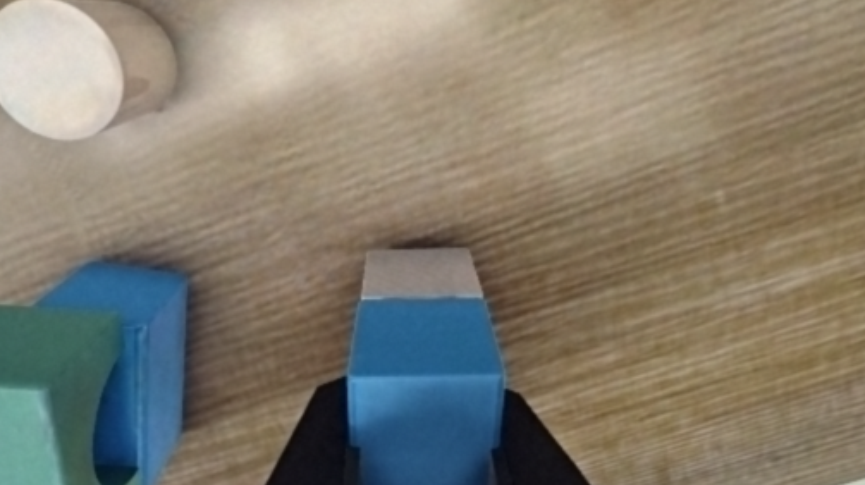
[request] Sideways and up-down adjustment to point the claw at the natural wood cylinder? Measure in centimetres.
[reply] 6 cm to the left and 8 cm up
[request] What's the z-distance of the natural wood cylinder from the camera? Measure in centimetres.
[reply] 11 cm
